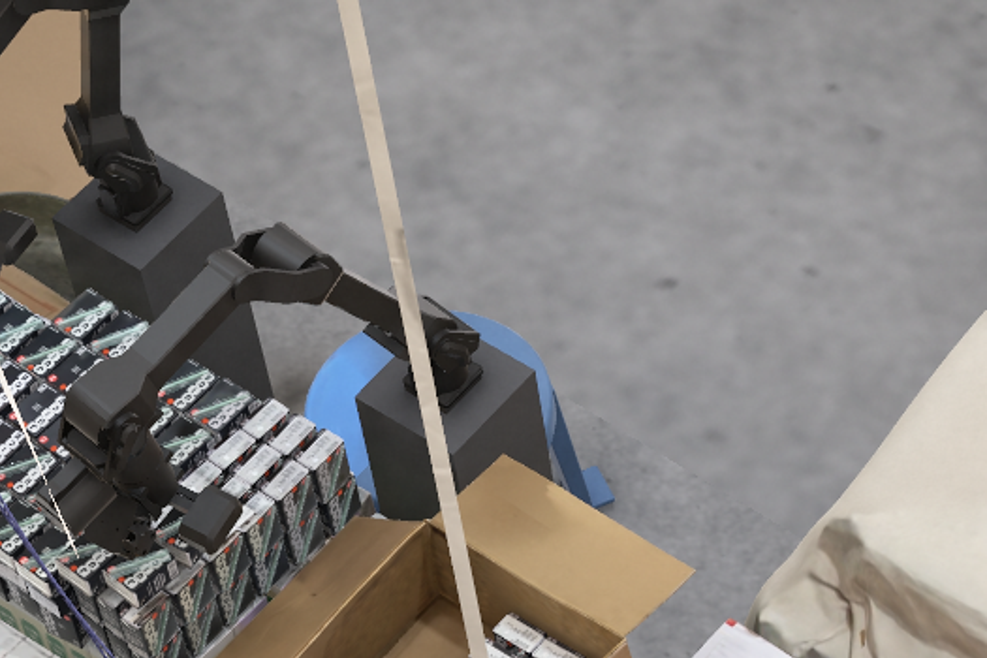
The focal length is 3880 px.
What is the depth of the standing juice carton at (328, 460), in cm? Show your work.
True span ≈ 5.1 cm
Edges: (312, 477), (345, 443)
Span in the image = √((345 − 312)² + (477 − 443)²) = 47 px
Depth = focal length × true span ÷ span in the image = 3880 × 5.1 ÷ 47 = 421.0 cm
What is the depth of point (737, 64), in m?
5.720
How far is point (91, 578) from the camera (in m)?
3.990
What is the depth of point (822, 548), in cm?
422.1
